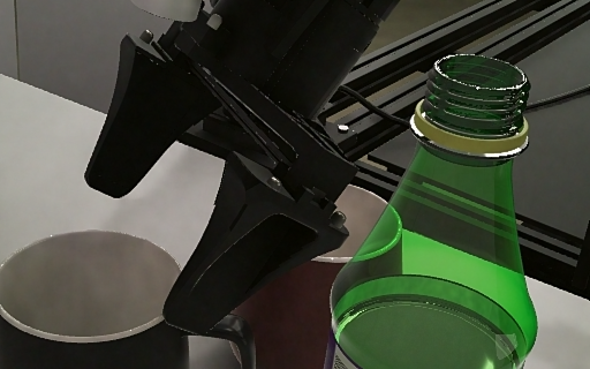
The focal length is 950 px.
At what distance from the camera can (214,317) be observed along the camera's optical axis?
1.230 feet

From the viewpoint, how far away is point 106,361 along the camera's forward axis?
0.383 metres

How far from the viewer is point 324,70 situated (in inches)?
14.84

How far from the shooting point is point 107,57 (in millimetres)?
1224

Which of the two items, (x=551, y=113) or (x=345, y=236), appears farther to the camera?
(x=551, y=113)

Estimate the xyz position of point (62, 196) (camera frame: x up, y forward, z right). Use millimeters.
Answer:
(-8, 647, -157)

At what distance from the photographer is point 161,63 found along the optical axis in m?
0.435

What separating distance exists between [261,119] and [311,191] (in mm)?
37

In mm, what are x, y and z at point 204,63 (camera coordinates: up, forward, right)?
(47, 372, -35)

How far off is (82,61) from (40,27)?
0.088 meters

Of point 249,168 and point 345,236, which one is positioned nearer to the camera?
point 249,168

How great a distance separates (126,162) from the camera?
0.450 meters

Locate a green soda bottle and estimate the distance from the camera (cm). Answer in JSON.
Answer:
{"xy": [455, 190], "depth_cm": 25.4}

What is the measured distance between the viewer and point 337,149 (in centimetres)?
36.6

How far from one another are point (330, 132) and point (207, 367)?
367 millimetres

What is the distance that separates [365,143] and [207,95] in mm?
455

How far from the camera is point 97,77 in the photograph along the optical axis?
1221mm

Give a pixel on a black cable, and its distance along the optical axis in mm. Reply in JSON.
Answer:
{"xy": [380, 113], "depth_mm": 896}
